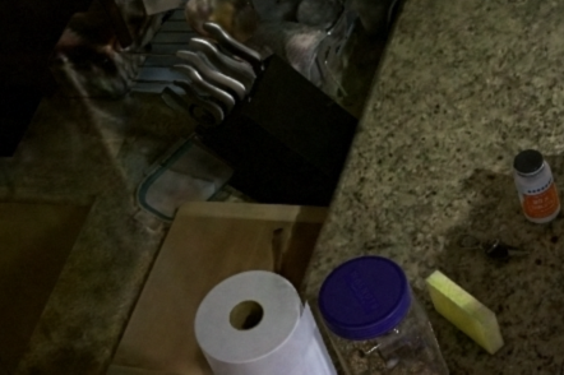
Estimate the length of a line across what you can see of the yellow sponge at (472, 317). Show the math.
True size ≈ 13.1 cm
Opposite edges: (425, 280), (503, 342)
Size in the image = √((503 − 425)² + (342 − 280)²) = 100 px
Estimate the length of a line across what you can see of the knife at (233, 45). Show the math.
True size ≈ 11.5 cm
Opposite edges: (204, 21), (263, 69)
Size in the image = √((263 − 204)² + (69 − 21)²) = 76 px
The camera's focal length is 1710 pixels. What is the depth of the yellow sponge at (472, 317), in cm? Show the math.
Distance = focal length × true size / size in the image = 1710 × 13.1 / 100 = 224.0 cm
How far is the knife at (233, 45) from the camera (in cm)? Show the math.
Distance = focal length × true size / size in the image = 1710 × 11.5 / 76 = 258.8 cm
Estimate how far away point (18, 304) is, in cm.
314.3
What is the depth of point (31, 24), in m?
3.260
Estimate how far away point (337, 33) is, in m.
2.806
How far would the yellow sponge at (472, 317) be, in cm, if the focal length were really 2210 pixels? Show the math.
Distance = focal length × true size / size in the image = 2210 × 13.1 / 100 = 289.5 cm
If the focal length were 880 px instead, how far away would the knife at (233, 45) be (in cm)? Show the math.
Distance = focal length × true size / size in the image = 880 × 11.5 / 76 = 133.2 cm
